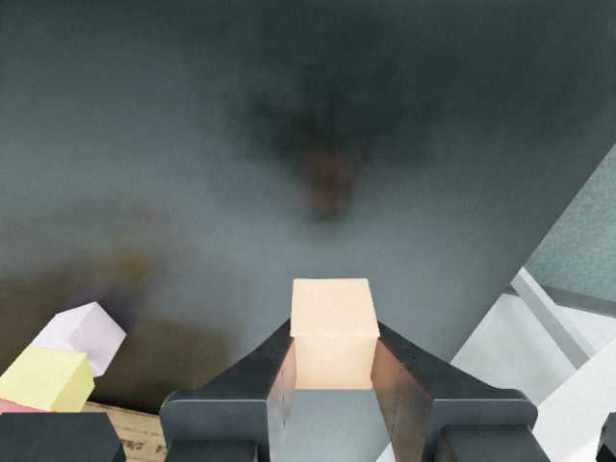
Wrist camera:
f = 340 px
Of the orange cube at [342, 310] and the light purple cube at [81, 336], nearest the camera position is the orange cube.
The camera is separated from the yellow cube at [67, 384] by 7.6 inches.
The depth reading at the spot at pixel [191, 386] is 11.1 inches.
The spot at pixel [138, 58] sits 6.1 inches from the camera.
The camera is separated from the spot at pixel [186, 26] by 5.8 inches.
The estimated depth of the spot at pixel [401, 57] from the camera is 6.0 inches.
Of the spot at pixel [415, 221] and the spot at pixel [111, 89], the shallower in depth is the spot at pixel [111, 89].
